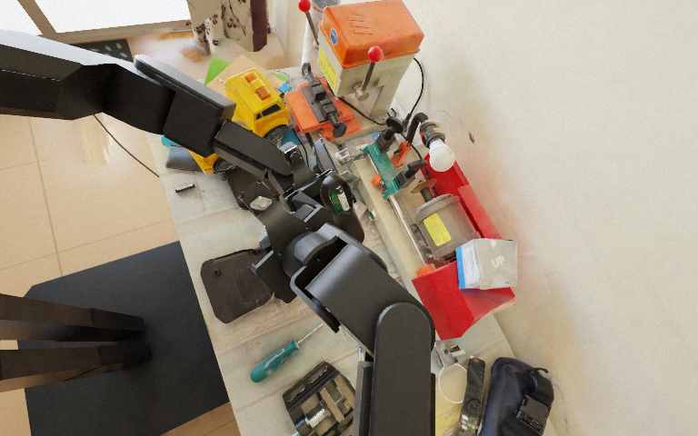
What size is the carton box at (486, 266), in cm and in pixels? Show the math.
Actual size ≈ 9.6 cm
Endpoints: (486, 237), (486, 289)
Size in the image = 289 - 237 = 52 px
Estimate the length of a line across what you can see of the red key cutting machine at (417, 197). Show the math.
Actual size ≈ 44.9 cm
Endpoints: (382, 132), (483, 317)
Size in the image = √((483 - 382)² + (317 - 132)²) = 211 px
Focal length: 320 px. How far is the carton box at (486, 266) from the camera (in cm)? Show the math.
Distance from the camera = focal length × actual size / size in the image = 320 × 9.6 / 52 = 59.1 cm
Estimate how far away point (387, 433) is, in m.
0.228
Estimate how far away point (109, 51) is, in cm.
171.1
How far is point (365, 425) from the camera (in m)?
0.237
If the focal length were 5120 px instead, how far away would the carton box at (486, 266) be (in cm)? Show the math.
Distance from the camera = focal length × actual size / size in the image = 5120 × 9.6 / 52 = 945.2 cm
